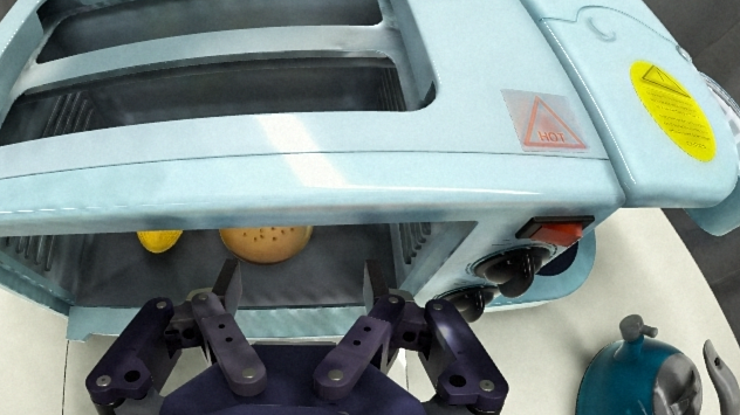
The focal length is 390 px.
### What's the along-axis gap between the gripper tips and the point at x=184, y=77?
10.4 cm

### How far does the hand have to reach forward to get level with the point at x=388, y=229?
7.1 cm

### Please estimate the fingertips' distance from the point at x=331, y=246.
6.5 cm

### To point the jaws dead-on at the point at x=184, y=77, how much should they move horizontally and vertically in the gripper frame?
9.3 cm left, then 10.6 cm up

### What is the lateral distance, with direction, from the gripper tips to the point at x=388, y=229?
5.9 cm right

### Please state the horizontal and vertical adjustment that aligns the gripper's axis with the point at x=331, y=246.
1.8 cm right, then 1.3 cm down

